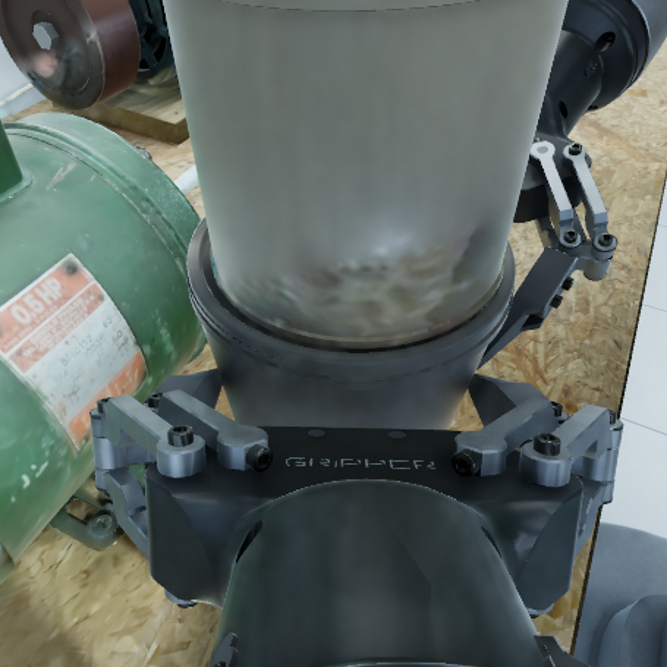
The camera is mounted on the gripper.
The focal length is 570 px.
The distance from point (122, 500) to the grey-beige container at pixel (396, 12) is 13.0cm.
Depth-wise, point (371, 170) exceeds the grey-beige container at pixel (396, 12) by 2.3cm.
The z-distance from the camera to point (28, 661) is 26.4cm.
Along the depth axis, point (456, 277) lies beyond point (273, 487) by 4.9cm.
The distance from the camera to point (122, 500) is 14.6cm.
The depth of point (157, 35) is 60.3cm.
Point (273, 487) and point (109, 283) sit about 17.4cm from each other.
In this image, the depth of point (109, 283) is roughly 25.4cm.
